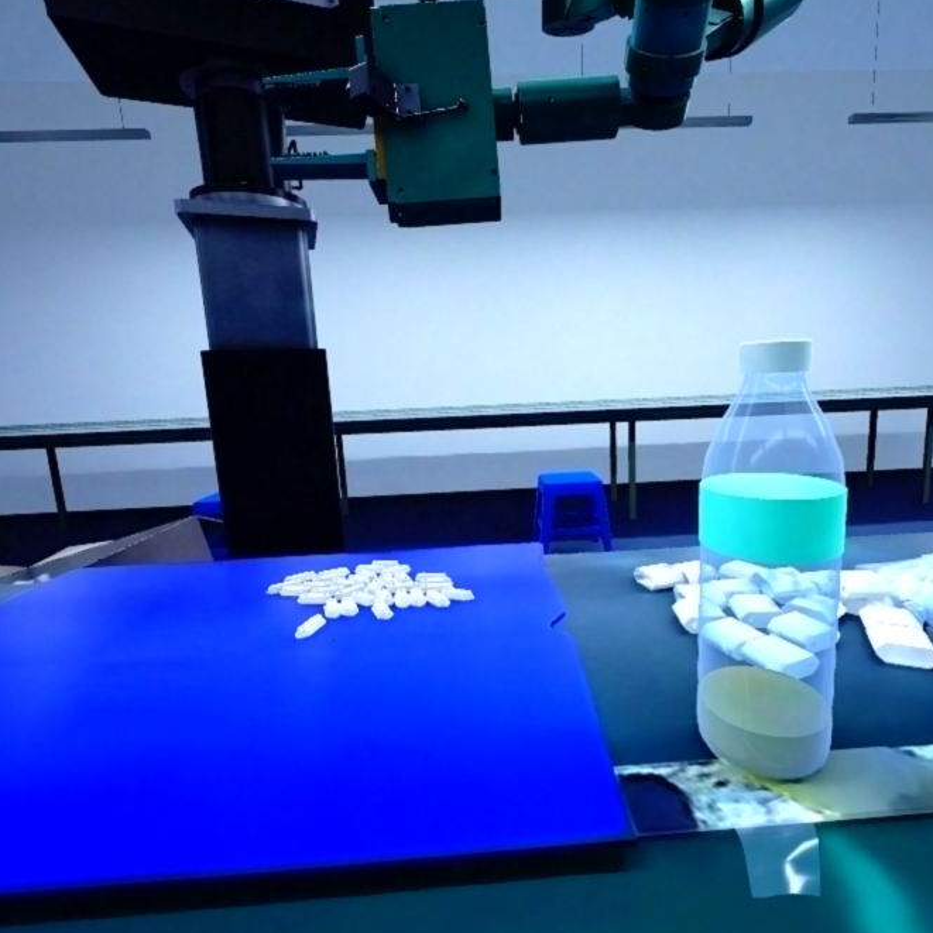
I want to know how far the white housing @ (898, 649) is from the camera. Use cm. 35.9 cm
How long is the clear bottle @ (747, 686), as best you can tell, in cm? 18.2 cm
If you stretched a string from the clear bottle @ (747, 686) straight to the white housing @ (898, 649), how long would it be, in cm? 19.5 cm
